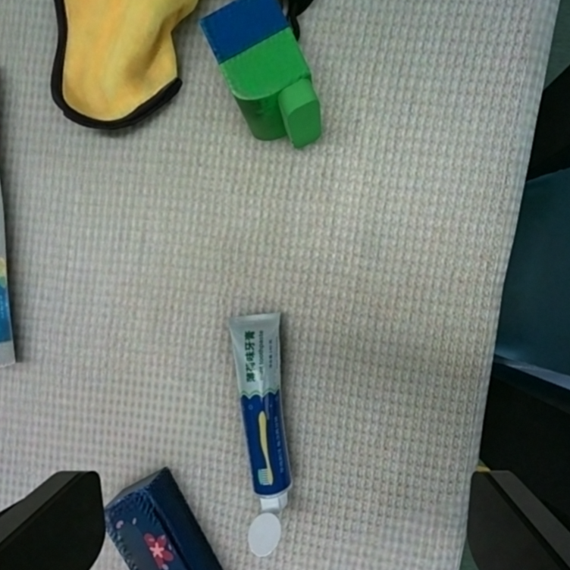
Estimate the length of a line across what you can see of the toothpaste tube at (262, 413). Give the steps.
True size ≈ 20.4 cm
Endpoints: (254, 314), (275, 548)
Size in the image = √((275 − 254)² + (548 − 314)²) = 235 px
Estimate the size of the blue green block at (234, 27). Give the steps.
True size ≈ 6.2 cm
Endpoints: (208, 42), (279, 3)
Size in the image = √((279 − 208)² + (42 − 3)²) = 81 px
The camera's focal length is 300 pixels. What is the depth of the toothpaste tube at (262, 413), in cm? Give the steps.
Depth = focal length × true size / size in the image = 300 × 20.4 / 235 = 26.0 cm
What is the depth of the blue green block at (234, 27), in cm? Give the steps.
Depth = focal length × true size / size in the image = 300 × 6.2 / 81 = 23.0 cm
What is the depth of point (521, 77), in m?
0.279
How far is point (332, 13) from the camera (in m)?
0.293
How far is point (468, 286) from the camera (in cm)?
29.0
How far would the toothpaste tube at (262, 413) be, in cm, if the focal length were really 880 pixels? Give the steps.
Depth = focal length × true size / size in the image = 880 × 20.4 / 235 = 76.4 cm
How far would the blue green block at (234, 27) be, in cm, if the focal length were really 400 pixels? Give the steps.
Depth = focal length × true size / size in the image = 400 × 6.2 / 81 = 30.6 cm
